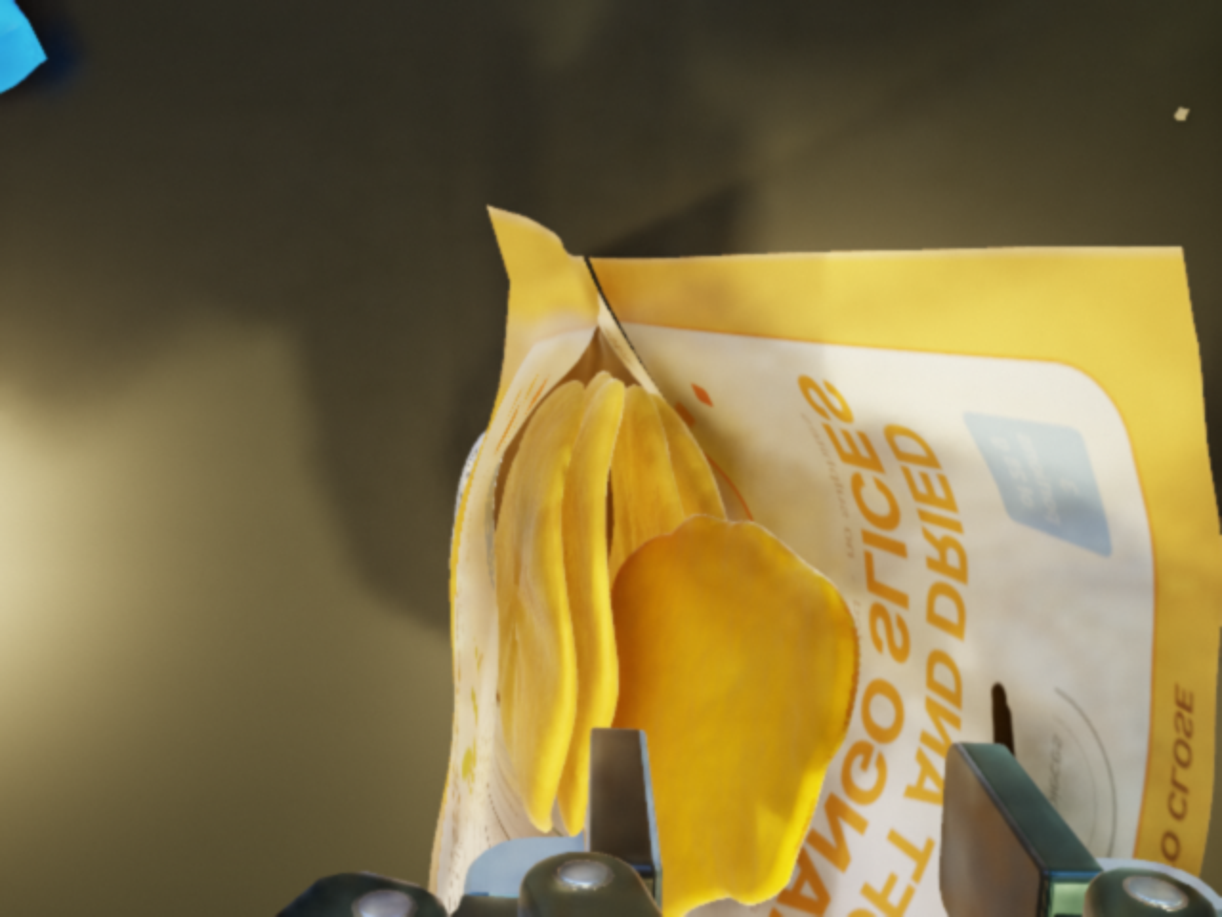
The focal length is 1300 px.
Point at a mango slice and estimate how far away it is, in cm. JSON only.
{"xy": [533, 663], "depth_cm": 22.8}
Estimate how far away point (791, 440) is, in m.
0.21
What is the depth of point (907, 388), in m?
0.17
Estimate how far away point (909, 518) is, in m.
0.19
